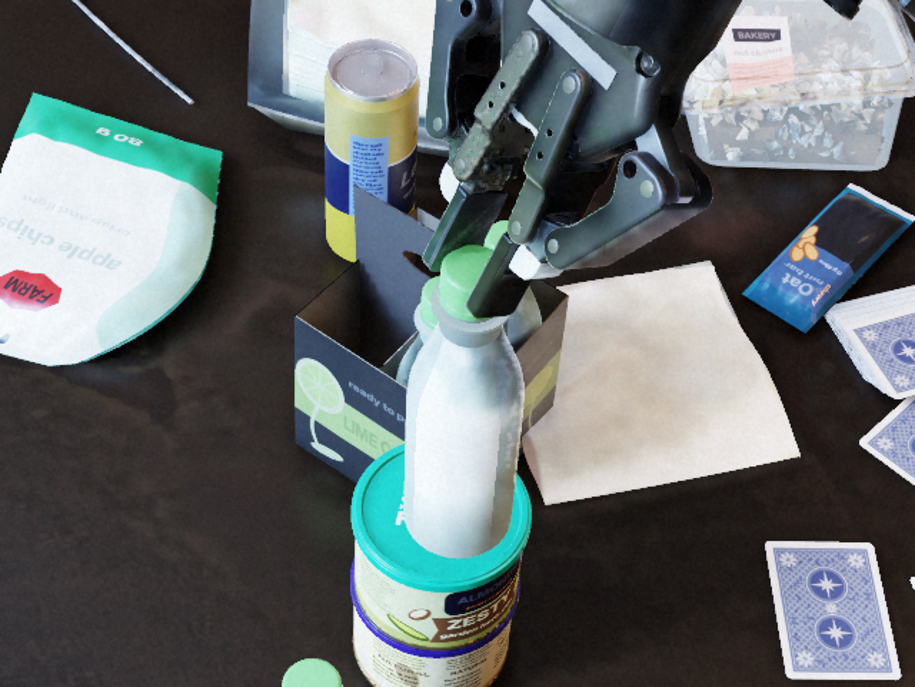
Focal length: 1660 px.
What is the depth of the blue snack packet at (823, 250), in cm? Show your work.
Real span: about 5.0 cm
Endpoints: (803, 230), (856, 283)
Span in the image = sqrt((856 - 803)^2 + (283 - 230)^2) = 75 px
Depth = focal length * real span / span in the image = 1660 * 5.0 / 75 = 110.7 cm
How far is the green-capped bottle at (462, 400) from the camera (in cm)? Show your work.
Real span: about 4.8 cm
Endpoints: (406, 399), (523, 403)
Span in the image = sqrt((523 - 406)^2 + (403 - 399)^2) = 117 px
Depth = focal length * real span / span in the image = 1660 * 4.8 / 117 = 68.1 cm
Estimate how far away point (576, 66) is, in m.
0.570
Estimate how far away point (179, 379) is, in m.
1.010
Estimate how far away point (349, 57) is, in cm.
99.6
